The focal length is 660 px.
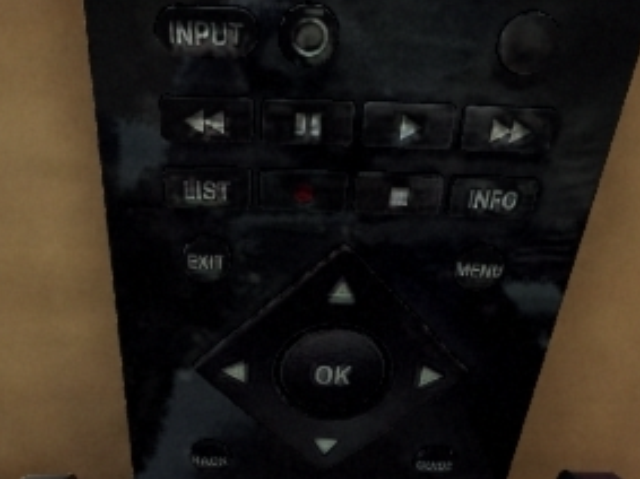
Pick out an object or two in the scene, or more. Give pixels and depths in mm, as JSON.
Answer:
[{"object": "black remote", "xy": [308, 66], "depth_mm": 67}]

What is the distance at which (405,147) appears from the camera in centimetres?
7.0

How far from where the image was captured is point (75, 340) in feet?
0.360

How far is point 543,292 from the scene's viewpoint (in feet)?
0.264

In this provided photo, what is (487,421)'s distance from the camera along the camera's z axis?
8.9 centimetres

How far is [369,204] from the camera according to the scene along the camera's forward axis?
73 mm

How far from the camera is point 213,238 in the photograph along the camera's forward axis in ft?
0.241

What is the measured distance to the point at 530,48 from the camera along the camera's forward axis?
6.6 centimetres

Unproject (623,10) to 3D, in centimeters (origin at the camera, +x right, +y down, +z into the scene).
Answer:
(2.8, -2.1, 6.7)

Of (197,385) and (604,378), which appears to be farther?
(604,378)

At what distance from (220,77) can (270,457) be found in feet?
0.171

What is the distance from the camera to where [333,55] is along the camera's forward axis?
0.217 feet

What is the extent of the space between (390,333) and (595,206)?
0.045 metres

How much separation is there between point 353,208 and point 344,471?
4.1 centimetres

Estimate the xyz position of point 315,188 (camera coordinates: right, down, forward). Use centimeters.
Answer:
(-0.1, -0.5, 7.1)

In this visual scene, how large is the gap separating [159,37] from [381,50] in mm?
21
